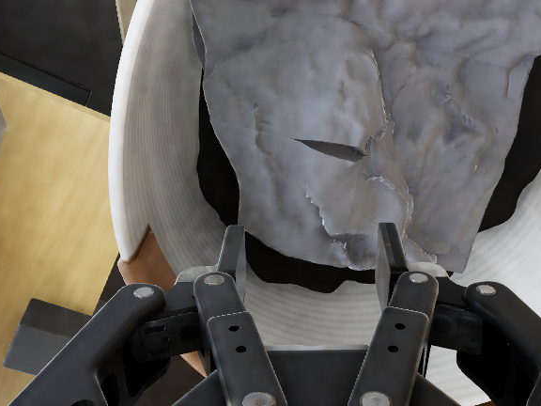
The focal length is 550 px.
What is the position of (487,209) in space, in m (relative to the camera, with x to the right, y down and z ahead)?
(0.208, 0.006, 0.516)

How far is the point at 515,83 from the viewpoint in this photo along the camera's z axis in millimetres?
396

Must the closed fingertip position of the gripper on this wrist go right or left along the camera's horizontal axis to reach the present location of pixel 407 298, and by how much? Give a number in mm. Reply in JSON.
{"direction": "right", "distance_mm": 23}

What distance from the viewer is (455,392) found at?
0.450 metres

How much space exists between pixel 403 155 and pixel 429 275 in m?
0.229

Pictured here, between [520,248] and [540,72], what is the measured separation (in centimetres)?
16.9

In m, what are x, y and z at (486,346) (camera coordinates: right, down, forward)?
(0.064, 0.042, 0.159)

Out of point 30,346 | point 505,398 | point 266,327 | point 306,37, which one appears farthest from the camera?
point 30,346

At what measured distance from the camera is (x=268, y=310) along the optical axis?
19.77 inches

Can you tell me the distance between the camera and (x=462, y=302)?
15.7 cm

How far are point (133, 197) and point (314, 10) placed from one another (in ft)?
0.544

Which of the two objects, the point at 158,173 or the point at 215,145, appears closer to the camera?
the point at 158,173

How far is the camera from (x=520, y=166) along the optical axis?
49.6 cm

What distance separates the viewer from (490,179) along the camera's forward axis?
0.404m

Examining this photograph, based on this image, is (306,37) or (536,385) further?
(306,37)

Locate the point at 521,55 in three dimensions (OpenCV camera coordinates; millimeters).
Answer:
(182, -106, 388)

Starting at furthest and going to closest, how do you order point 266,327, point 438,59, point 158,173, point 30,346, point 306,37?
1. point 30,346
2. point 266,327
3. point 158,173
4. point 438,59
5. point 306,37

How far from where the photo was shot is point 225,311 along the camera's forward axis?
15.3 centimetres

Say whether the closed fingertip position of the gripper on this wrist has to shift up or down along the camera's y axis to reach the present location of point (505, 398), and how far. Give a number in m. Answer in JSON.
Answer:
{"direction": "down", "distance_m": 0.036}

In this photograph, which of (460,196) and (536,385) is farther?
(460,196)

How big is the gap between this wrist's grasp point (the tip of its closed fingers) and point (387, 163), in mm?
175

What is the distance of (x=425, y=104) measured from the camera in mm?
384

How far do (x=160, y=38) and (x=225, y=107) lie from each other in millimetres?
66

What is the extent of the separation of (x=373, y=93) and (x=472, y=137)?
0.093 meters

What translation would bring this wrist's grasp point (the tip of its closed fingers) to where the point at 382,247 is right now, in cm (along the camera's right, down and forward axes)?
(2.3, 0.0, -2.3)

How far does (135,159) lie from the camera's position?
35.0 cm

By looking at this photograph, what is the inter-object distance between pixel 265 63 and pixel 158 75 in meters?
0.092
